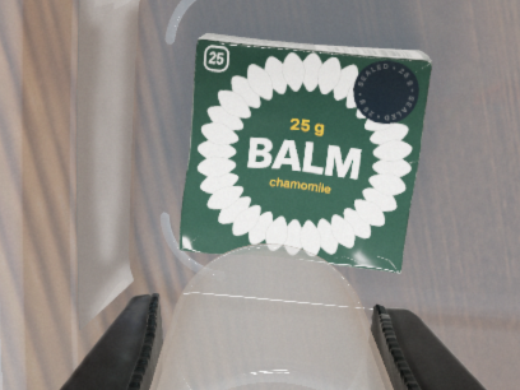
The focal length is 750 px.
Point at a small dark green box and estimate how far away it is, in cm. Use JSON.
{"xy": [344, 196], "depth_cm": 21.0}
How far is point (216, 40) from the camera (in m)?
0.206
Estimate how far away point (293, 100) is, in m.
0.205
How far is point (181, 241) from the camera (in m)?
0.217
